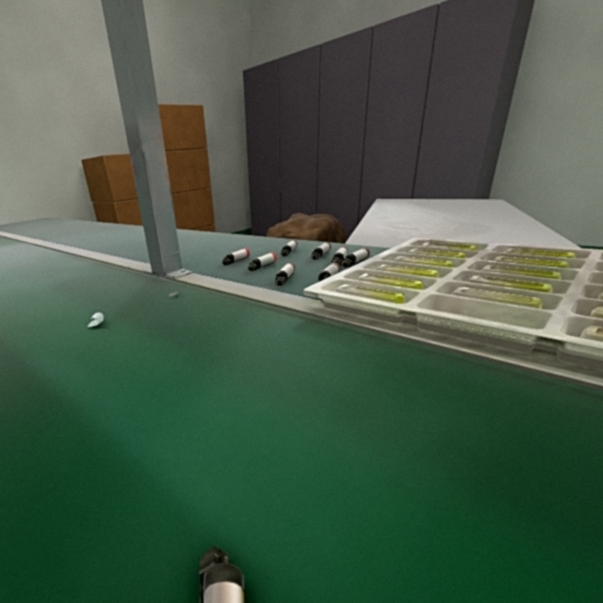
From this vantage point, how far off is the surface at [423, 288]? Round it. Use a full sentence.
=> The camera is separated from the surface at [423, 288] by 49 cm.
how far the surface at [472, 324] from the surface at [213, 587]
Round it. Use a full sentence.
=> The direct distance between the surface at [472, 324] and the surface at [213, 587] works out to 30 cm.
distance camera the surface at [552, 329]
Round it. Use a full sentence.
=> Seen from the camera, the surface at [552, 329] lies at a depth of 34 cm.
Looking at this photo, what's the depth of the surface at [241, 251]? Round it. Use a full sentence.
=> In camera coordinates, the surface at [241, 251] has a depth of 70 cm.
